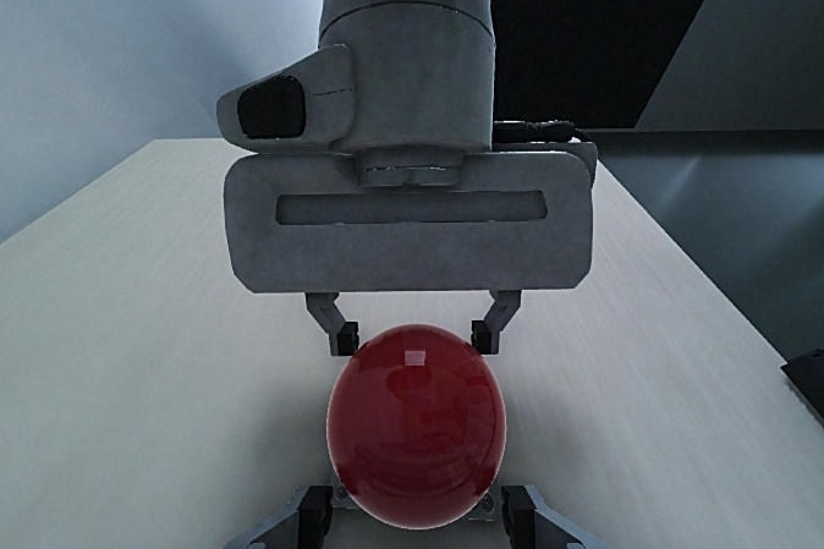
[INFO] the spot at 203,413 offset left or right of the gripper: Left by 14 centimeters.
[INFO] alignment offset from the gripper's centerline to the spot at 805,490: Right by 21 centimeters, down by 1 centimeter.
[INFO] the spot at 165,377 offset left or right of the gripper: Left by 18 centimeters.
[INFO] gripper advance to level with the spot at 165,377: 6 centimeters.
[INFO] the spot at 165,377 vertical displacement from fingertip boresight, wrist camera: Up by 4 centimeters.
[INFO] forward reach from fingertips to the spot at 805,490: 2 centimeters.
